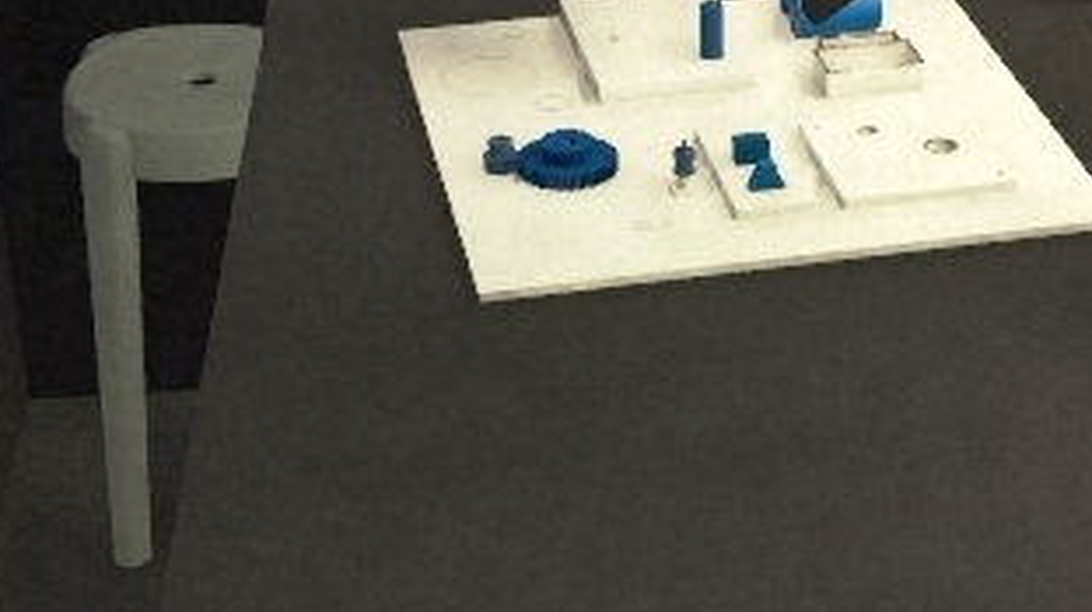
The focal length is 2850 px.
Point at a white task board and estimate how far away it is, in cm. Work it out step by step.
Pixel: (904, 89)
Edge pixels: (434, 160), (1024, 91)
Size in pixels = sqrt((1024 - 434)^2 + (160 - 91)^2) = 594 px
True size: about 38.4 cm
Distance from the camera = focal length * true size / size in pixels = 2850 * 38.4 / 594 = 184.2 cm
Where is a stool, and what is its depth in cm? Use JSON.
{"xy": [152, 110], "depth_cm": 272.6}
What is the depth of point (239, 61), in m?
2.83
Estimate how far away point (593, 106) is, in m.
1.82
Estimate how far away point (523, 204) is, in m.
1.70
